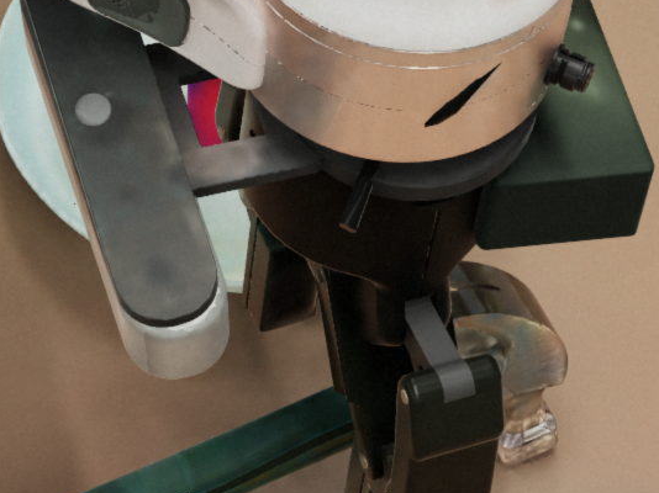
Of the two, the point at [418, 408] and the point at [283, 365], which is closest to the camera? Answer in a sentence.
Of the point at [283, 365] and the point at [418, 408], the one nearer the lens is the point at [418, 408].
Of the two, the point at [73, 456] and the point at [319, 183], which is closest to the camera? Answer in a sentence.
Of the point at [319, 183] and the point at [73, 456], the one nearer the lens is the point at [319, 183].
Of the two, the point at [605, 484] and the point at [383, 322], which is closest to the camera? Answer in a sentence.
Of the point at [383, 322] and the point at [605, 484], the one nearer the lens is the point at [383, 322].
